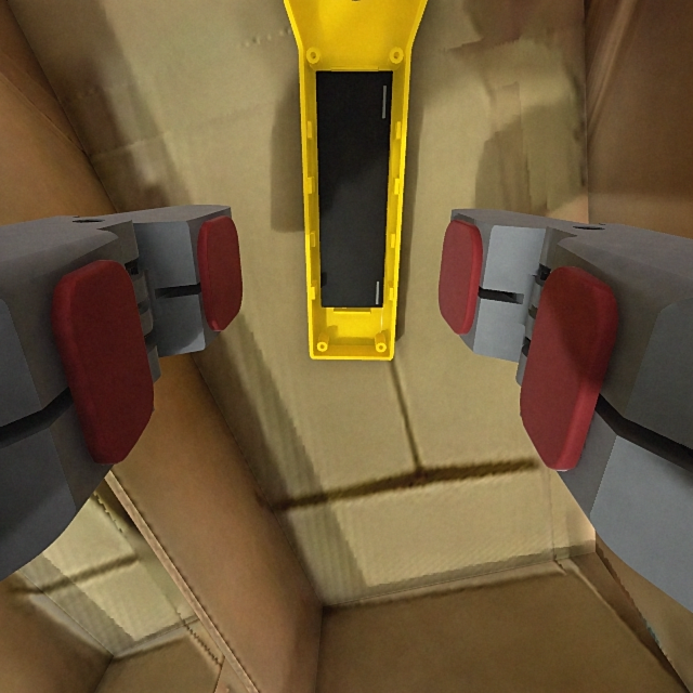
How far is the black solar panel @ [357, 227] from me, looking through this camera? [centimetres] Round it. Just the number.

18

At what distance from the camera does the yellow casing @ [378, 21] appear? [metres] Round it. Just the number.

0.16

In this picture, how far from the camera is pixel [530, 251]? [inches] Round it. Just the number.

4

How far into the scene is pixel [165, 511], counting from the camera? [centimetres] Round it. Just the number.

16

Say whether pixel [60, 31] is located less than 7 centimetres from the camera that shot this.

No.

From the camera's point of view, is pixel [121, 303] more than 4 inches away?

No.

